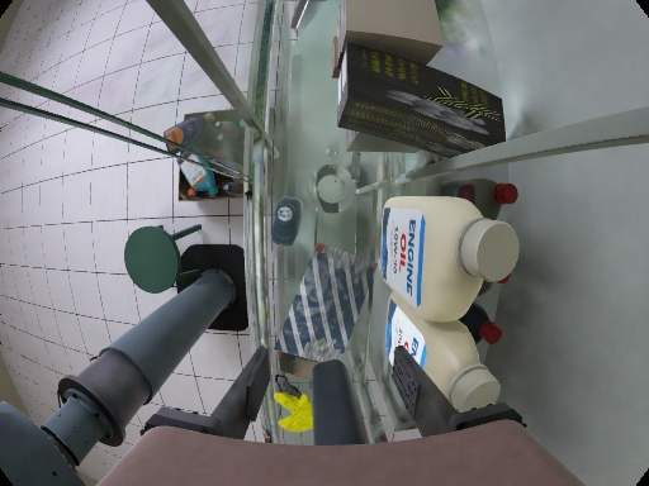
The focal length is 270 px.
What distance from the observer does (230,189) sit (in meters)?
1.017

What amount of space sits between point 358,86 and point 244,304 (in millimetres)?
1195

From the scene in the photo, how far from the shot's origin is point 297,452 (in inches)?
2.46

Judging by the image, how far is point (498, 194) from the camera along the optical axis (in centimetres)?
42.5

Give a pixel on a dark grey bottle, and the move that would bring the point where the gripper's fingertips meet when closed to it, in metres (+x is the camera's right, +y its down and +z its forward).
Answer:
(331, 403), offset (0.004, 0.118, 0.131)

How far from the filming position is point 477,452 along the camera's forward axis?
5.4 centimetres

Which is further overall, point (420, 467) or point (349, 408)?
point (349, 408)

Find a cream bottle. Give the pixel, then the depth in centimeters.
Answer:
[412,224], 25.4 centimeters

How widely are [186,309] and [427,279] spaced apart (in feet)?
2.691

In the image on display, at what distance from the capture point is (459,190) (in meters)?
0.558

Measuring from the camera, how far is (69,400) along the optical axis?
0.989ft

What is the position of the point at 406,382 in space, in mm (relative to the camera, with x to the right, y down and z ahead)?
(46, 79, 135)

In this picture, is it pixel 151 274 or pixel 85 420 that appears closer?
pixel 85 420

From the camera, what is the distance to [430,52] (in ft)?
0.807

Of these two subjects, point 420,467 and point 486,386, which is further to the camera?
point 486,386

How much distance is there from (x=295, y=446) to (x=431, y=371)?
21.2 centimetres

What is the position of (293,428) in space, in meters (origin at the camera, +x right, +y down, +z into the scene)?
(-0.055, 0.328, 0.401)

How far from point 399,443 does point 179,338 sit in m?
0.790

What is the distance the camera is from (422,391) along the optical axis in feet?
0.376

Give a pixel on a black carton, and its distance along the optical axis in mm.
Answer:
(397, 134), 333 mm
